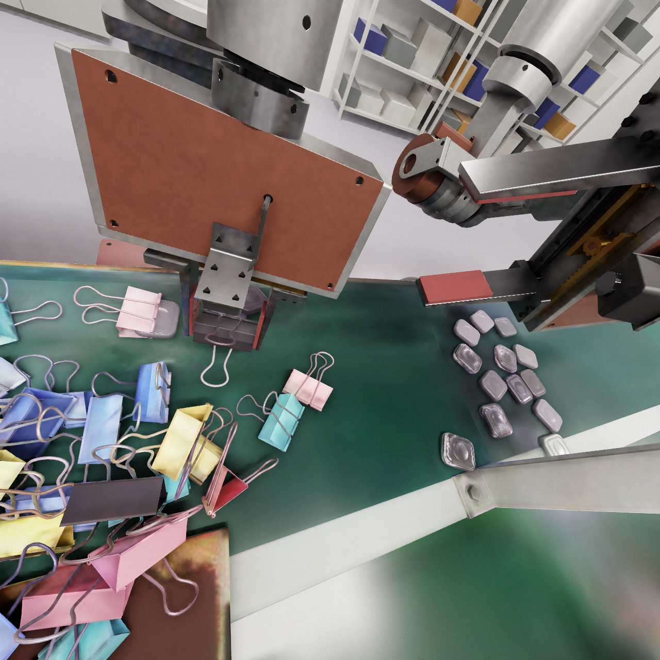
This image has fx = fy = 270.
For this image, determine the depth of the pink clip located at (122,558). Tell me briefly. Somewhere near 6.6 in.
What distance separates the yellow clip located at (170,457) from the camera? Tell me briefly. It's about 8.1 in away.
Looking at this photo, is point (116,274) farther from the camera than point (219,468)? Answer yes or no. yes
Estimate the real-world distance between the blue binder clip located at (148,389) and point (67,152). Tell me briefly. Straight line: 72.1 in.
Depth estimate for the black binder clip located at (214,329), please. Tell me briefly. I'd say 9.1 in.
